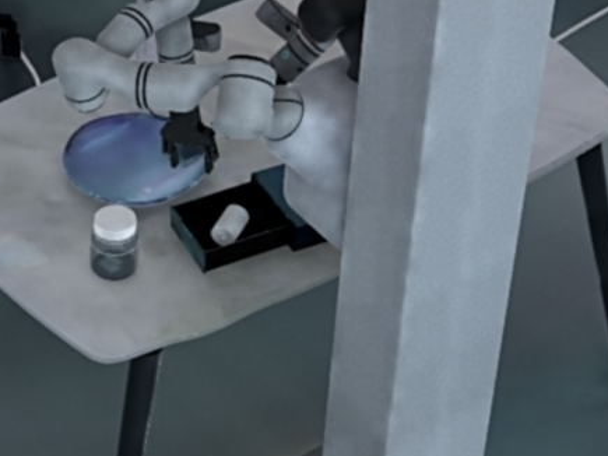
Input: What distance separates pixel column 316, row 204 from the clear jar @ column 111, row 253?
Output: about 37 centimeters
Input: Calculate the distance from pixel column 302, row 62 to pixel column 172, row 72.
Output: about 59 centimeters
Input: What's the range from the camera to pixel column 449, row 116?
Output: about 367 centimeters
Input: Pixel column 505, row 69 is how far from pixel column 449, row 116?
Output: about 11 centimeters
